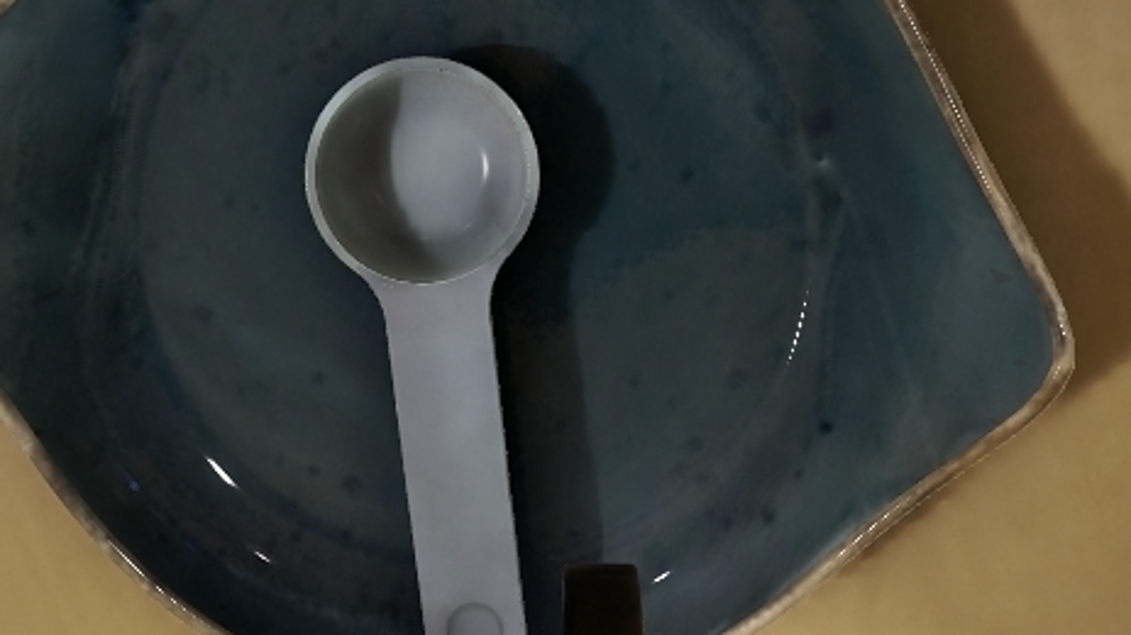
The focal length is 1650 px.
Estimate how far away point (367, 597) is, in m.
0.337
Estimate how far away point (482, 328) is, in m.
0.305
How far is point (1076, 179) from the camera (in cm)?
33.2
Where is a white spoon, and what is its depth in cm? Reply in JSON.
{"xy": [382, 177], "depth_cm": 32.0}
